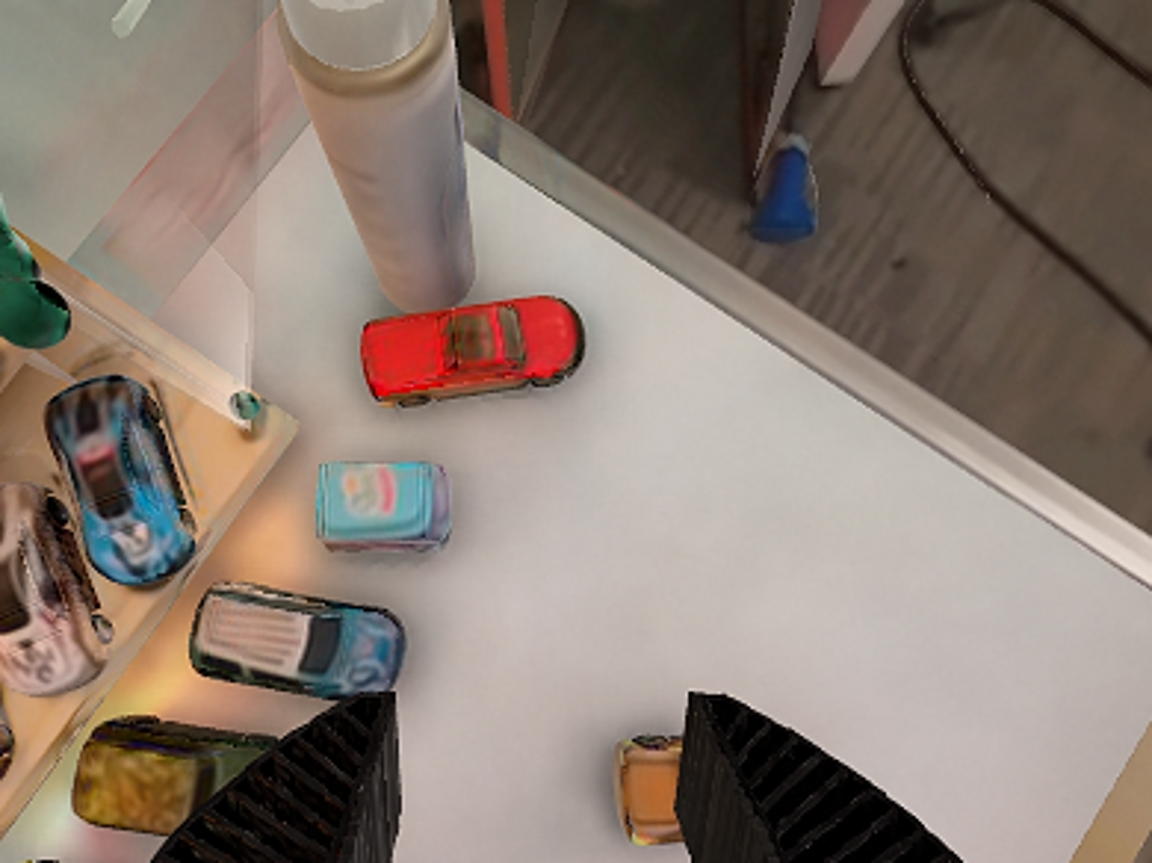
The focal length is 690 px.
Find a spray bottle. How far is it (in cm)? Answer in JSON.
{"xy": [355, 122], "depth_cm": 14.0}
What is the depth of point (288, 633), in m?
0.203
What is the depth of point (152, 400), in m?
0.219
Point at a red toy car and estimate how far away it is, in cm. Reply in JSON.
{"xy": [441, 365], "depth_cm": 21.9}
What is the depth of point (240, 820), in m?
0.095
